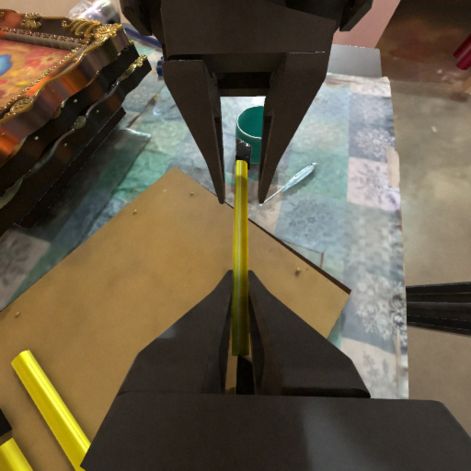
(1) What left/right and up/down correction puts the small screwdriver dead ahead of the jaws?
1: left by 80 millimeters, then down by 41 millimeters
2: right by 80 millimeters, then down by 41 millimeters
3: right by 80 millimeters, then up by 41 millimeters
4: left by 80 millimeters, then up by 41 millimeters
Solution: 3: right by 80 millimeters, then up by 41 millimeters
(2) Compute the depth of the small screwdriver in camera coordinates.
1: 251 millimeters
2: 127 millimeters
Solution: 1: 251 millimeters
